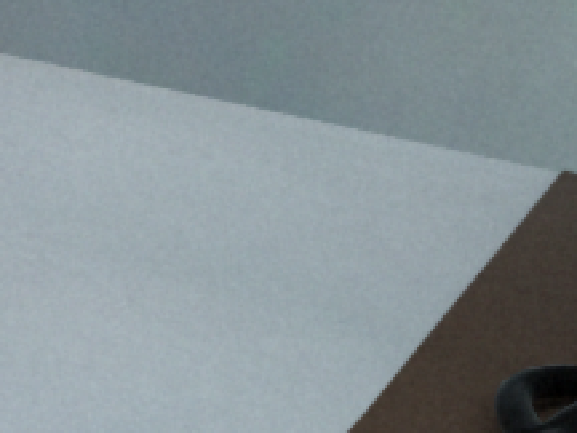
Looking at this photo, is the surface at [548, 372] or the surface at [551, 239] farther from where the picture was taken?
surface at [551, 239]
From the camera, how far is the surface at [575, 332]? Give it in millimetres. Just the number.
447
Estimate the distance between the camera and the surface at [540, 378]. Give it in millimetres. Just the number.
365
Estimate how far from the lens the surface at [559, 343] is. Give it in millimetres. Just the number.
432
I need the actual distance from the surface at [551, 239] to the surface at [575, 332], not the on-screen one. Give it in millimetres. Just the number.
143
